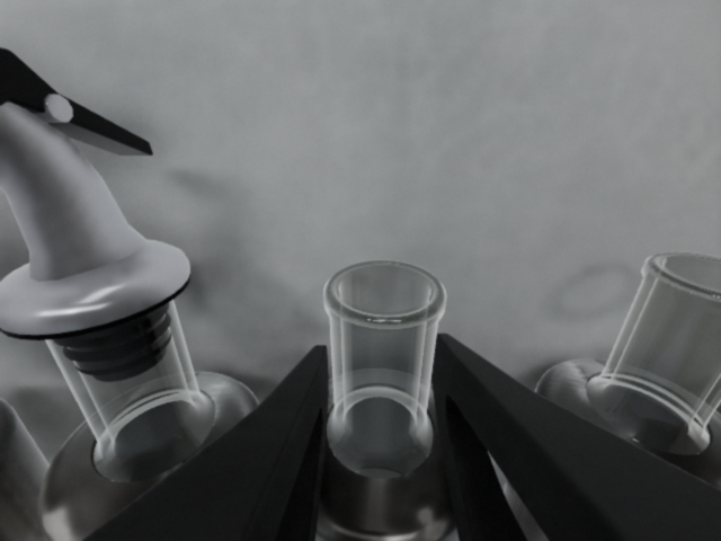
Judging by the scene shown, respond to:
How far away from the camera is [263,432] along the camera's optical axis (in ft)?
0.155

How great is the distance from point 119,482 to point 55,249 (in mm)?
55

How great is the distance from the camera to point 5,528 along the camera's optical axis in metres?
0.093

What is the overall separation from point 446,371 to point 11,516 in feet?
0.409

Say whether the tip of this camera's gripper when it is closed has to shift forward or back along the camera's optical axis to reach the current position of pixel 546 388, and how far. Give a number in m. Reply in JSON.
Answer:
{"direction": "forward", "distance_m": 0.021}

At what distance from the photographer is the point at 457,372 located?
0.066 meters

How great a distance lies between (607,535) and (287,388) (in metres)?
0.046

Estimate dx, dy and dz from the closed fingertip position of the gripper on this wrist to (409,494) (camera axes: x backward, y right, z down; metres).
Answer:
(0.011, 0.006, 0.028)

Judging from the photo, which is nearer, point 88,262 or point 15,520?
point 88,262

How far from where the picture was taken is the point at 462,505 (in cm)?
6.6

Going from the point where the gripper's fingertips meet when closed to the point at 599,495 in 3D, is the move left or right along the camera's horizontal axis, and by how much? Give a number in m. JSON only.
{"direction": "right", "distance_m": 0.017}

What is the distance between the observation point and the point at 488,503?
0.065m

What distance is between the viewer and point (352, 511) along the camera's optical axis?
76 mm

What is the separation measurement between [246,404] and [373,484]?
0.045 metres

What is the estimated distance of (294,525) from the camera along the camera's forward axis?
0.064 m

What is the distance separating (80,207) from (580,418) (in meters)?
0.085

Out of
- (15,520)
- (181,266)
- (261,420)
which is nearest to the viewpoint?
(261,420)

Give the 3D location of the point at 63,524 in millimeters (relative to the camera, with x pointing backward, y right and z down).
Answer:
(-75, -64, 55)

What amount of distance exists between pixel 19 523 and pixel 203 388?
0.060 m

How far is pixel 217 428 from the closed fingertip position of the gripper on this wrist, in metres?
0.047

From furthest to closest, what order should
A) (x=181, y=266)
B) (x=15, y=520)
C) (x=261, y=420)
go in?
(x=15, y=520), (x=181, y=266), (x=261, y=420)

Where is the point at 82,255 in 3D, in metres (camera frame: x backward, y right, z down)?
(-0.062, -0.050, -0.003)

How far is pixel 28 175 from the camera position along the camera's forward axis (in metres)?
0.055

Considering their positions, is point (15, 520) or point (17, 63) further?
point (15, 520)

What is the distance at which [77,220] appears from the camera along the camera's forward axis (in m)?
0.061

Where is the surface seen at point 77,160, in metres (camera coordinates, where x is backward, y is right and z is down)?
(-0.061, -0.050, -0.019)
